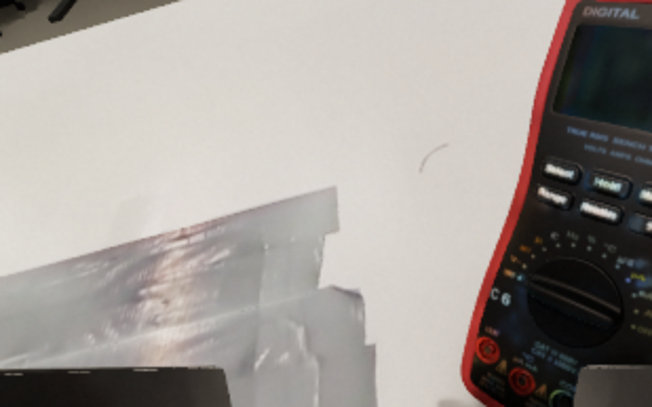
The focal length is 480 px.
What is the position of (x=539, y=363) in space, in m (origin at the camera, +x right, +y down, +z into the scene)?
(0.085, 0.064, 0.178)

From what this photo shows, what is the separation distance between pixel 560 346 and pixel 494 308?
0.03 m

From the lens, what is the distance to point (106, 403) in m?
0.07

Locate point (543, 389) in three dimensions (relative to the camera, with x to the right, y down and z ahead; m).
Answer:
(0.087, 0.074, 0.177)

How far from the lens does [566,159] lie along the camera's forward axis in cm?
16.6

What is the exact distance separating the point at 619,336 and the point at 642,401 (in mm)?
108

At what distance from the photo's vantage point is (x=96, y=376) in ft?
0.22

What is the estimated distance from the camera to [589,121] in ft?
0.52

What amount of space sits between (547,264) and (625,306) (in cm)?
3.1

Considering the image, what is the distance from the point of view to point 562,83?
0.546 feet

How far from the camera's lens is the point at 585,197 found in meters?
0.16

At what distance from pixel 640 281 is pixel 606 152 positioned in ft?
0.15

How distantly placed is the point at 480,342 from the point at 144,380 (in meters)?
0.15

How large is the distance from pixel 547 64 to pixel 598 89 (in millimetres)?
21

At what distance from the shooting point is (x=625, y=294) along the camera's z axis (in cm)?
15.4

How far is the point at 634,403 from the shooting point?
0.07 m

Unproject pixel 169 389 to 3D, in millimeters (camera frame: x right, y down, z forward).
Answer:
(-24, 30, 83)

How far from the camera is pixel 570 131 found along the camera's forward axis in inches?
6.47
